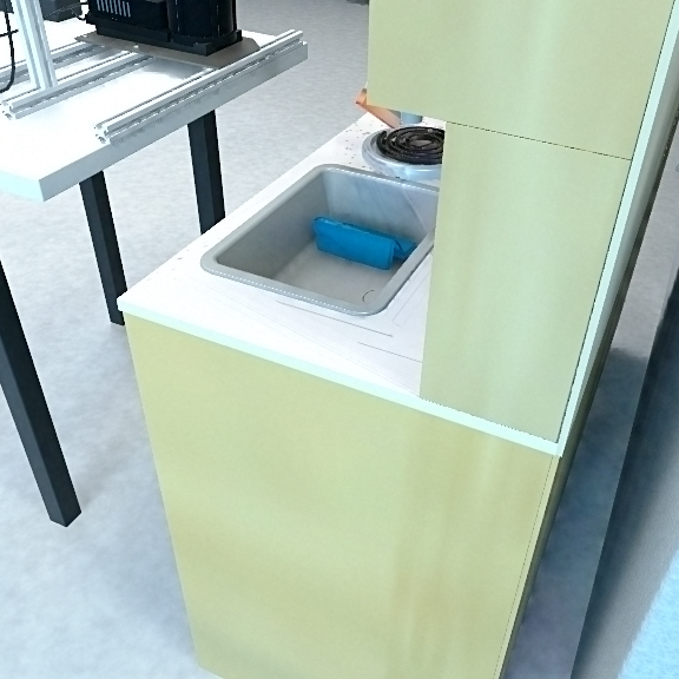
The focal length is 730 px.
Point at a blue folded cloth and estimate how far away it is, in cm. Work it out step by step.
Location: (348, 237)
Endpoints: (314, 231), (405, 258)
Span in pixels = √((405 − 314)² + (258 − 231)²) = 95 px
True span ≈ 10.7 cm
Distance = focal length × true span ÷ span in pixels = 730 × 10.7 ÷ 95 = 82.2 cm
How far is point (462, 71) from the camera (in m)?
0.397
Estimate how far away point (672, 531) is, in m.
0.463
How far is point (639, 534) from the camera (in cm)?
65.3
